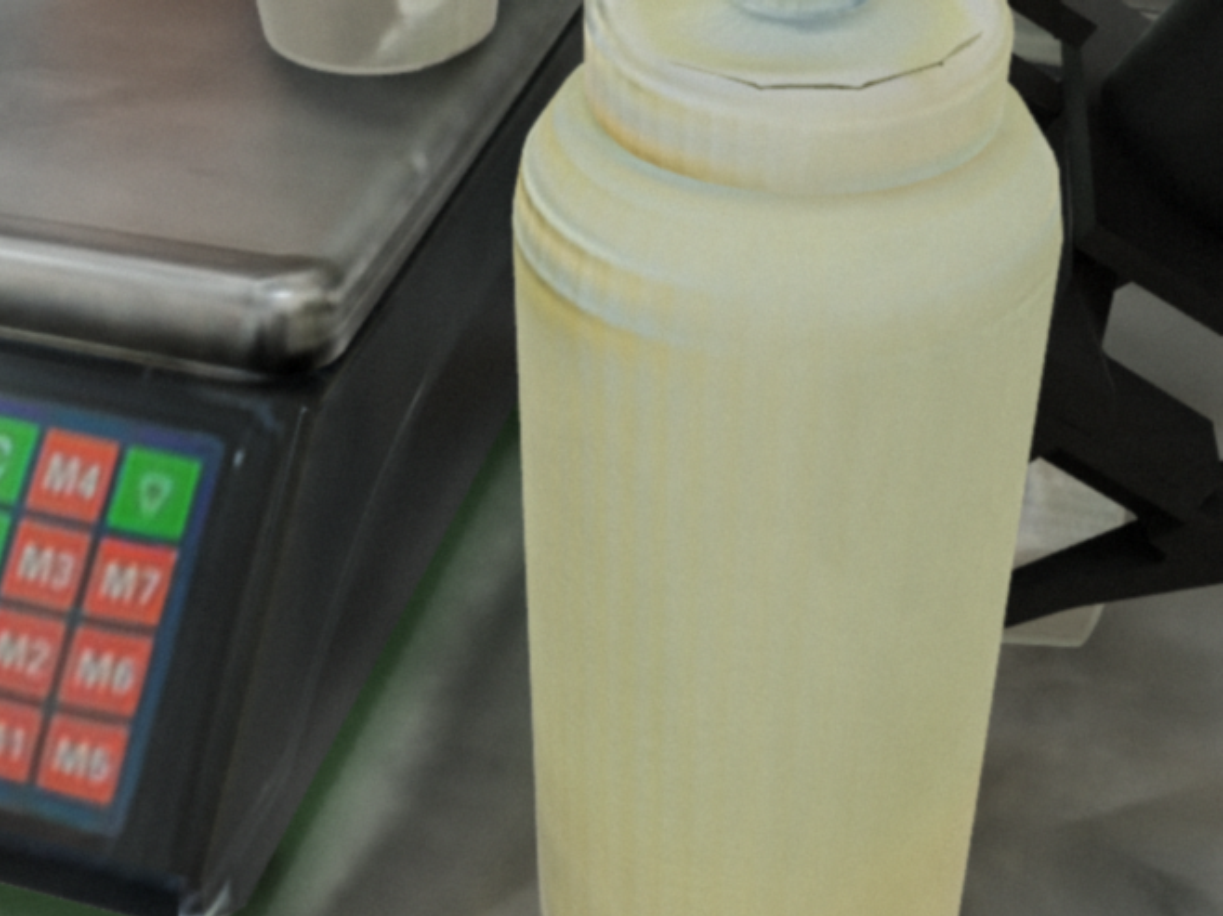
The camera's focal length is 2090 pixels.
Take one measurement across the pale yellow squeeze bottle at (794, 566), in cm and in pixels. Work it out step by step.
Actual size: about 7.2 cm
Opposite edges: (526, 566), (1012, 566)
Apparent size = 1012 - 526 = 486 px
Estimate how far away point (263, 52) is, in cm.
46.2
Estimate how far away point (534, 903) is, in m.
0.42
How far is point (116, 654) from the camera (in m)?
0.39
